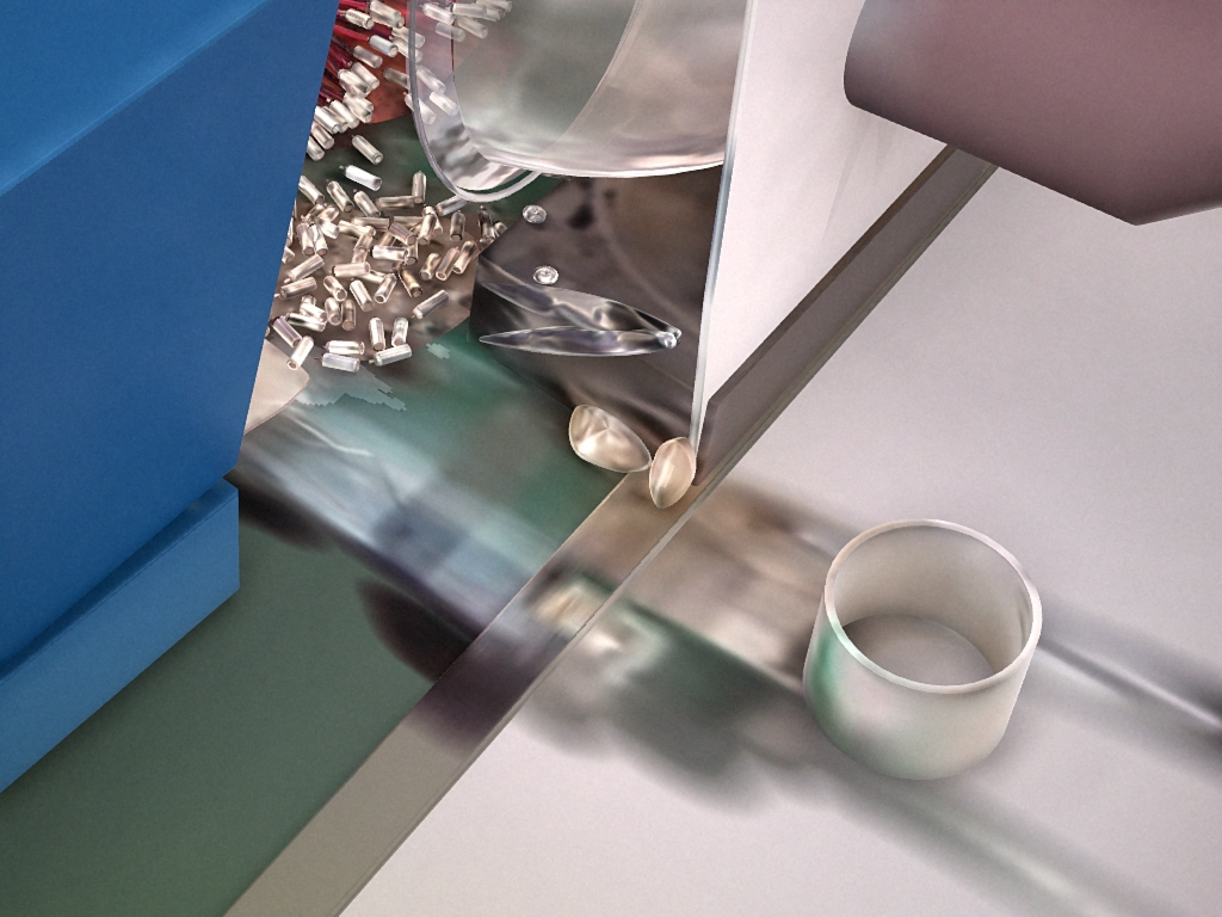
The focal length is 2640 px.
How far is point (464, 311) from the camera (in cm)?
100.2
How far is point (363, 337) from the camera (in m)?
0.986
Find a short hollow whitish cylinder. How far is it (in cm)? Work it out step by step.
Location: (936, 560)
Edges: (873, 770), (962, 525)
Size in pixels = √((962 − 873)² + (770 − 525)²) = 261 px
Real size ≈ 8.8 cm
Distance from the camera = focal length × real size / size in pixels = 2640 × 8.8 / 261 = 89.0 cm
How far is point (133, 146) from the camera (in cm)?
64.2
